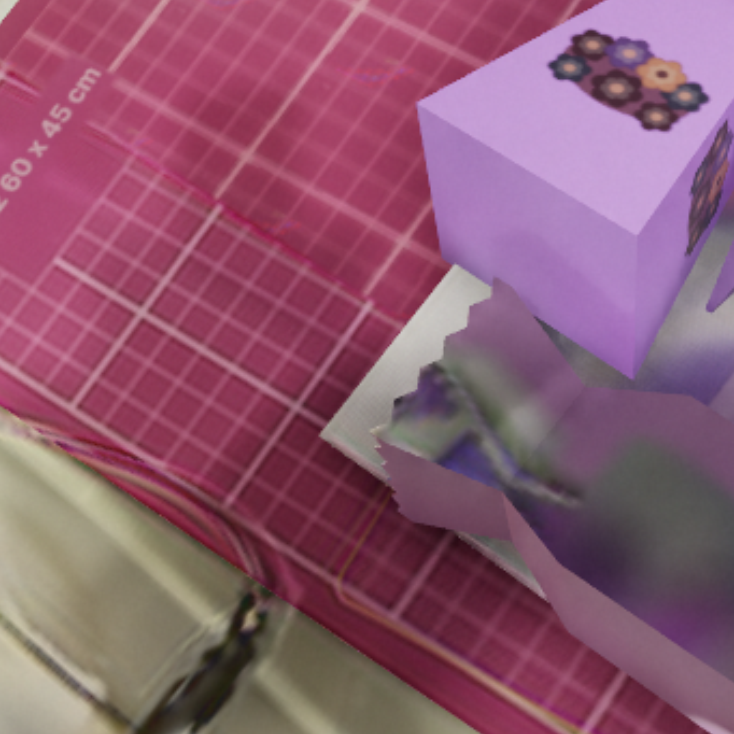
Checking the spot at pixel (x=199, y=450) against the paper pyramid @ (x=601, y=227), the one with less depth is the paper pyramid @ (x=601, y=227).
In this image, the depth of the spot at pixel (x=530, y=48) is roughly 14 inches.
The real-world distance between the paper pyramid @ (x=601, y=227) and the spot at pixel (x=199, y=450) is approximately 5 inches.
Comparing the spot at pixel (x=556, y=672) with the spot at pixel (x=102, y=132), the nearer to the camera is the spot at pixel (x=556, y=672).
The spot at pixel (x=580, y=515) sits 12 inches from the camera.
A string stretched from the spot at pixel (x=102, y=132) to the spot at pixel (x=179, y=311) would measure 2 inches.
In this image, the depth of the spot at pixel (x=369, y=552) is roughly 14 inches.
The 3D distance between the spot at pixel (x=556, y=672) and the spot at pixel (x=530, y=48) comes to 5 inches.
